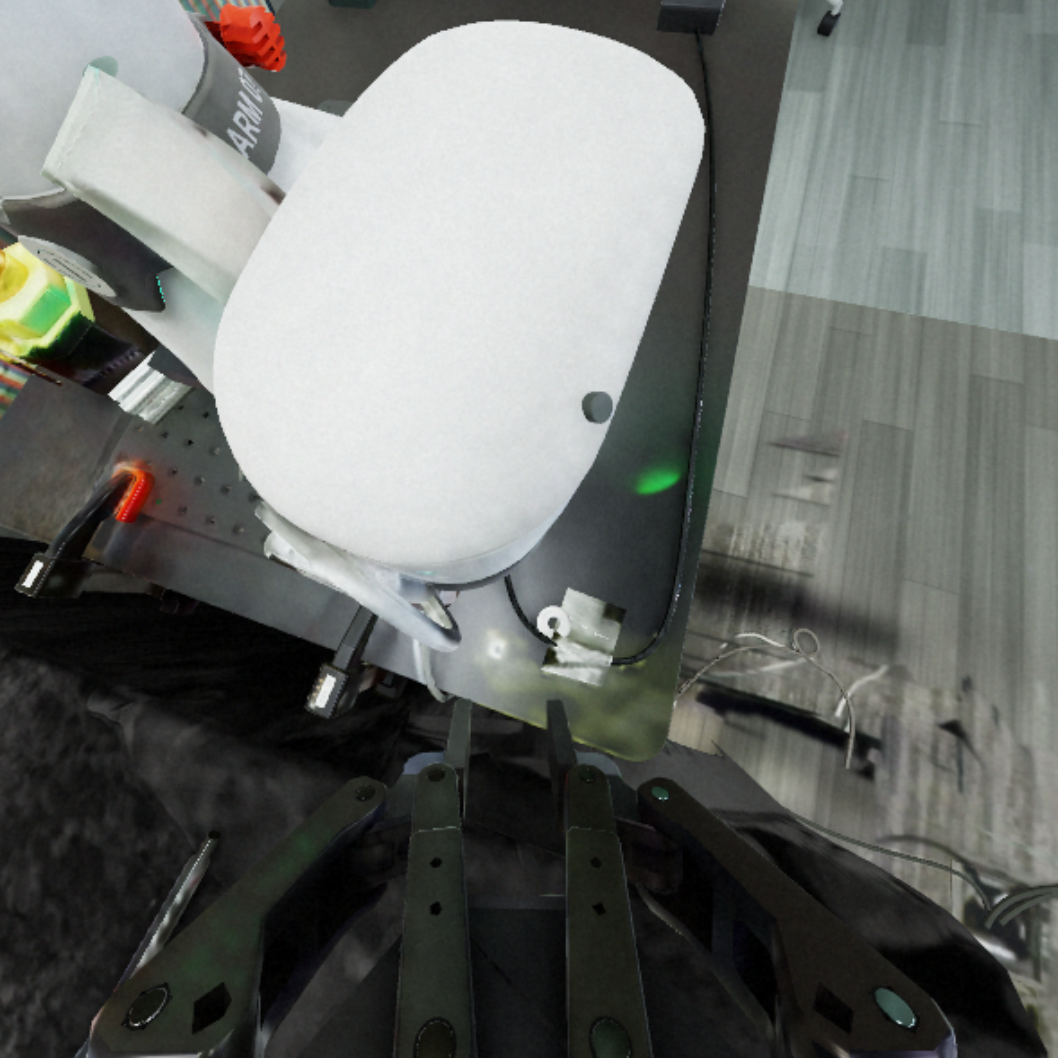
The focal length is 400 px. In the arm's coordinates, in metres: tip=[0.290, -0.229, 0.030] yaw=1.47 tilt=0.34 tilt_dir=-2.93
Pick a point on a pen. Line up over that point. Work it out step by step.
Pen: at (151, 938)
Going straight down, the gripper lands at: (522, 679)
Offset right in the picture ≈ -0.172 m
Offset up in the picture ≈ -0.106 m
Picture right, in the arm's axes = (cos(yaw), sin(yaw)) = (cos(1.47), sin(1.47)) = (0.101, 0.995)
Picture up, in the arm's axes = (-sin(yaw), cos(yaw)) = (-0.995, 0.101)
Move = offset right × picture right + offset up × picture up = -0.172 × (0.101, 0.995) + (-0.106) × (-0.995, 0.101) = (0.088, -0.182) m
Goal = tip + move = (0.290, -0.229) + (0.088, -0.182) = (0.378, -0.411) m
Distance to move = √(0.088² + (-0.182)²) = 0.202 m
Lined up to begin with (within 0.02 m)? 0.202 ≥ 0.02, so no
